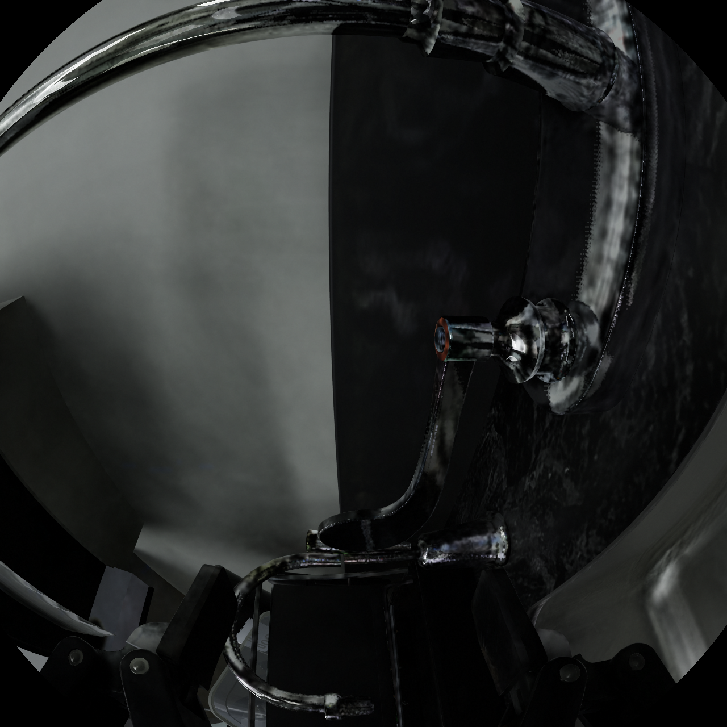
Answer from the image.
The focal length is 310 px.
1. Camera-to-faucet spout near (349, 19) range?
4.1 cm.
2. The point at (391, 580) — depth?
The point at (391, 580) sits about 34.8 cm away.
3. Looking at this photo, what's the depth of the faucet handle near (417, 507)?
11.6 cm from the camera.
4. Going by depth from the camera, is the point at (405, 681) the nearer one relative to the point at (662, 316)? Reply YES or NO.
NO.
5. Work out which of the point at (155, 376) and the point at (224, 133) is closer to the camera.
The closer one is the point at (224, 133).
